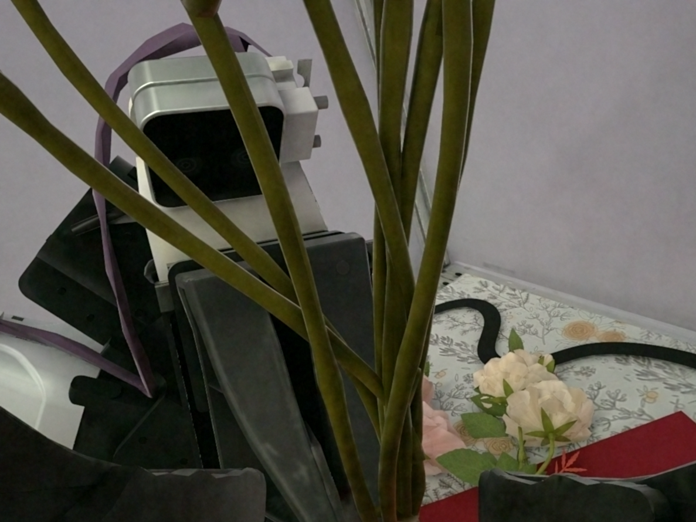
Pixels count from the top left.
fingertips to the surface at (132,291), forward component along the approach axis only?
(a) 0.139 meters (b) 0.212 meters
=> a
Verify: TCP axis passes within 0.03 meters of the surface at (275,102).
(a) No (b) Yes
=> a
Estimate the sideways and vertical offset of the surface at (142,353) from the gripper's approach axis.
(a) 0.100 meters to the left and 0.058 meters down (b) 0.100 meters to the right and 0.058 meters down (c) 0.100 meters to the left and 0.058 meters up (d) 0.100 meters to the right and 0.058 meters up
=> a
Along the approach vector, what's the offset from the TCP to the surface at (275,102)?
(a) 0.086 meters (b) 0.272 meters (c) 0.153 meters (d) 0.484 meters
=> a
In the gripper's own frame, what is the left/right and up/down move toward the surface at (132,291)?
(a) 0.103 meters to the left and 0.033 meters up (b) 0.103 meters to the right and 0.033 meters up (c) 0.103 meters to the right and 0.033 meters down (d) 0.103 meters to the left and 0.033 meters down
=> d
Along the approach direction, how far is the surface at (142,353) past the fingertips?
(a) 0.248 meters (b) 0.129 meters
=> b
